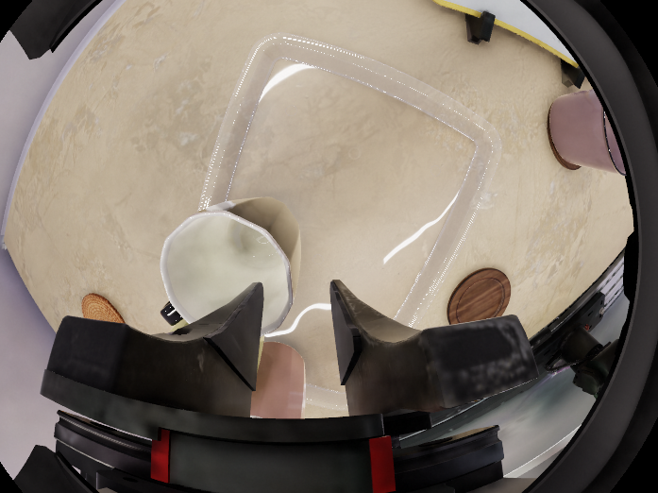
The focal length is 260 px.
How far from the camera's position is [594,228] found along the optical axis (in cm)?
24.4

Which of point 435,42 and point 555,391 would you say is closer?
point 435,42

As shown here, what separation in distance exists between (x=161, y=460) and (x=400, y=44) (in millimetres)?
290

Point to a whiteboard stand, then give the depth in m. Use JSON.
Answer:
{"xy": [474, 35], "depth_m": 0.168}

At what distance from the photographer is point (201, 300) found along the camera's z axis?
166 mm

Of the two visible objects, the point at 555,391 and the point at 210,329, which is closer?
the point at 210,329

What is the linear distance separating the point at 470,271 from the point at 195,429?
0.296 meters

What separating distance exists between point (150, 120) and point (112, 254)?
17.7 centimetres

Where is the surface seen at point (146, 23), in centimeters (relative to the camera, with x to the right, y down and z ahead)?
(-20.1, -25.7, 16.6)

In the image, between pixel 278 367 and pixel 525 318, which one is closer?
pixel 278 367

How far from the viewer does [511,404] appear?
34.6 cm

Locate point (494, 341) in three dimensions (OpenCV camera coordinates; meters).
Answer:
(0.026, 0.015, 0.034)

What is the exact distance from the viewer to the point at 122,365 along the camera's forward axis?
0.029 meters

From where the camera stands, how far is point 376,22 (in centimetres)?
18.2

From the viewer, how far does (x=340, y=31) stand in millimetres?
186

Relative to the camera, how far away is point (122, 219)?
241 millimetres

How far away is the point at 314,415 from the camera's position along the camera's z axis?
1.112 ft

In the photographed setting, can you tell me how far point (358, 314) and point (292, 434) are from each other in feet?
0.228
